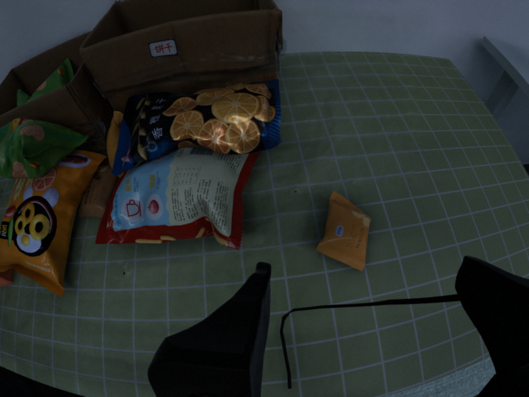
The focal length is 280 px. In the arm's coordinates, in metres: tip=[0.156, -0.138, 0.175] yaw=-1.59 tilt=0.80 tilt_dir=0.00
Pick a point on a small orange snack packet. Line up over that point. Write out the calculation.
Small orange snack packet: pixel (341, 245)
Going straight down, the gripper lands at: (321, 314)
Error right in the picture ≈ 0.020 m
Error up in the picture ≈ 0.072 m
Picture right, in the arm's axes = (cos(yaw), sin(yaw)) = (cos(-1.59), sin(-1.59)) = (-0.019, -1.000)
Picture up, in the arm's axes = (-sin(yaw), cos(yaw)) = (1.000, -0.019)
Move = error right · picture right + error up · picture up = 0.020 · (-0.019, -1.000) + 0.072 · (1.000, -0.019) = (0.072, -0.021) m
Target = tip + move = (0.156, -0.138) + (0.072, -0.021) = (0.228, -0.159) m
Length of the move = √(0.072² + (-0.021)²) = 0.075 m
Already lined up (within 0.02 m)? 0.075 ≥ 0.02, so no
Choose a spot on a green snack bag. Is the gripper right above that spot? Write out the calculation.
Green snack bag: pixel (25, 143)
Going straight down, the gripper lands at: (321, 314)
Error right in the picture ≈ -0.359 m
Error up in the picture ≈ 0.140 m
Picture right, in the arm's axes = (cos(yaw), sin(yaw)) = (cos(-1.59), sin(-1.59)) = (-0.019, -1.000)
Picture up, in the arm's axes = (-sin(yaw), cos(yaw)) = (1.000, -0.019)
Move = error right · picture right + error up · picture up = -0.359 · (-0.019, -1.000) + 0.140 · (1.000, -0.019) = (0.147, 0.356) m
Target = tip + move = (0.156, -0.138) + (0.147, 0.356) = (0.303, 0.218) m
Length of the move = √(0.147² + 0.356²) = 0.385 m
Lined up (within 0.02 m)? 0.385 ≥ 0.02, so no
